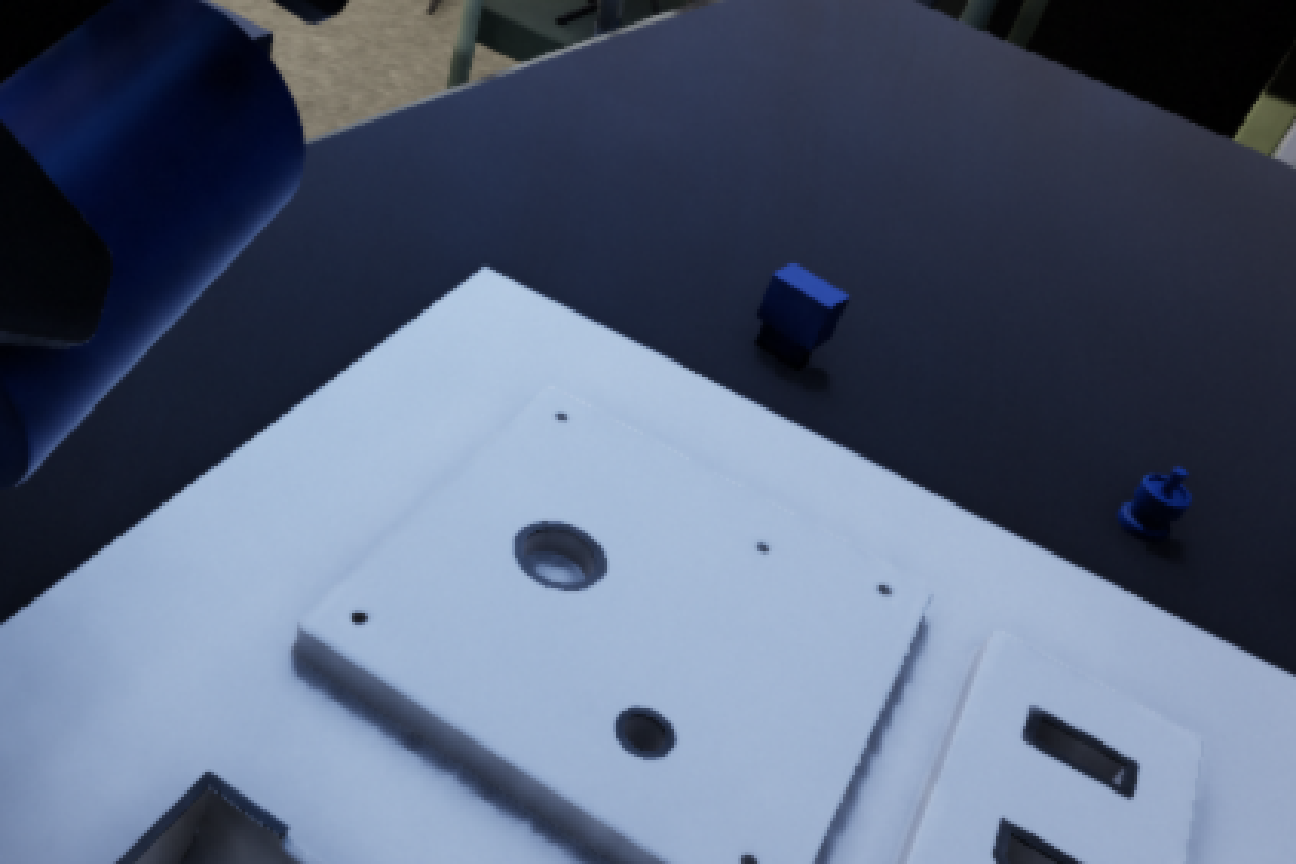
Q: How much jaw opening does the blue rectangular block at [798, 298] require? Tell me briefly.
A: The breadth of the blue rectangular block at [798, 298] is about 0.9in.
